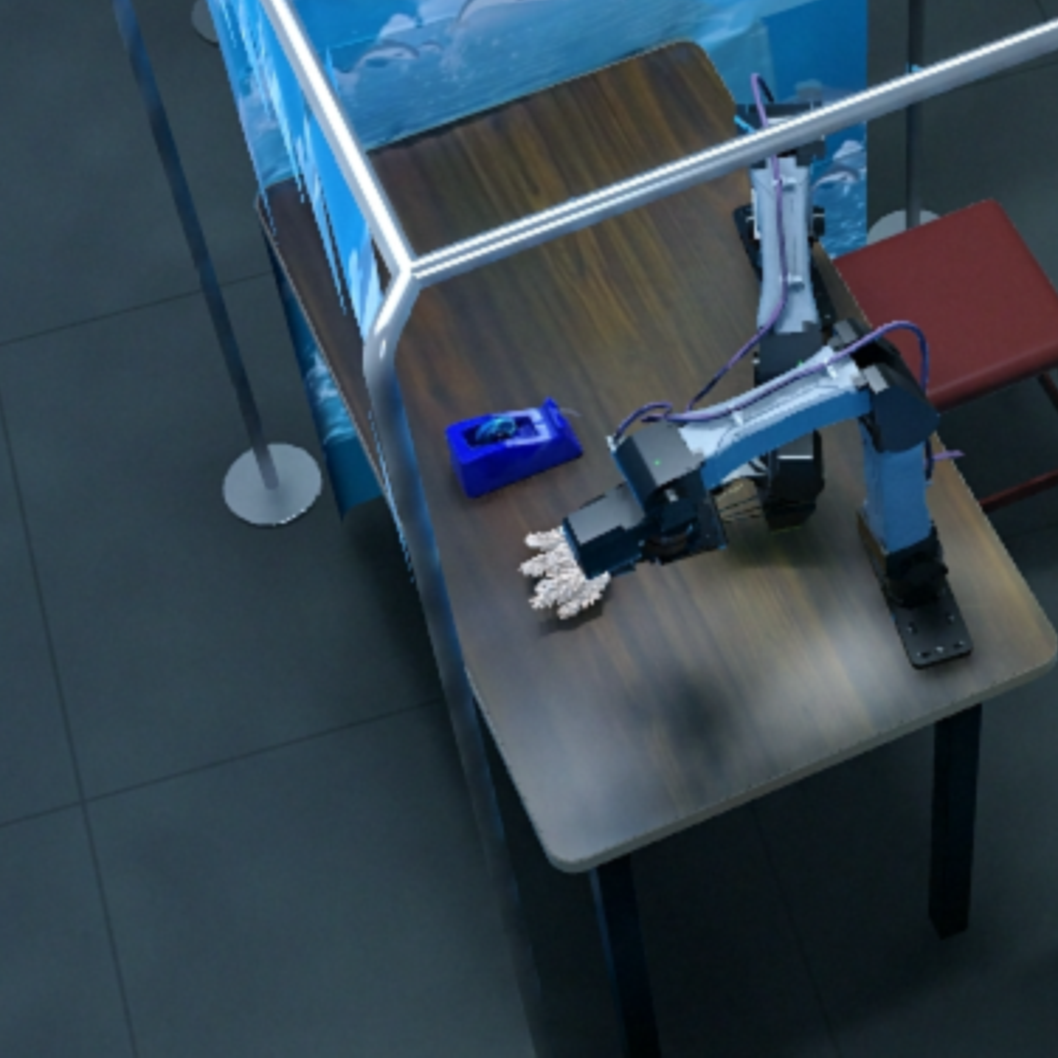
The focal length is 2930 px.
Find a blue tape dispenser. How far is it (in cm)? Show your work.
Position in the image: (527, 457)
Edges: (453, 466), (567, 421)
Apparent size = √((567 − 453)² + (466 − 421)²) = 123 px
Actual size ≈ 13.7 cm
Depth = focal length × actual size / apparent size = 2930 × 13.7 / 123 = 326.3 cm
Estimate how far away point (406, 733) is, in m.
3.981
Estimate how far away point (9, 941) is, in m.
3.843
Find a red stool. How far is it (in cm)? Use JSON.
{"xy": [997, 330], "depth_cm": 372.5}
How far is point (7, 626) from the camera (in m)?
4.108
